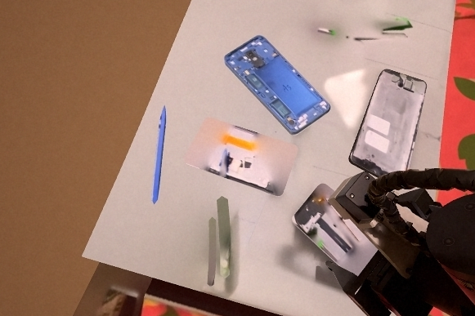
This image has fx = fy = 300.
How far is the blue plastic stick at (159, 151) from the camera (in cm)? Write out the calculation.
True span ≈ 15.1 cm
Edge pixels: (154, 203), (164, 106)
Span in pixels = √((164 - 154)² + (203 - 106)²) = 98 px
Distance = focal length · true span / span in pixels = 300 · 15.1 / 98 = 46.2 cm
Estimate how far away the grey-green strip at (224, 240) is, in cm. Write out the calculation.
True span ≈ 10.1 cm
Edge pixels: (222, 196), (226, 276)
Span in pixels = √((226 - 222)² + (276 - 196)²) = 80 px
Distance = focal length · true span / span in pixels = 300 · 10.1 / 80 = 37.9 cm
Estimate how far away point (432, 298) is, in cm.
24.3
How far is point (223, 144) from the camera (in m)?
0.438
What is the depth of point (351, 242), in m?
0.387
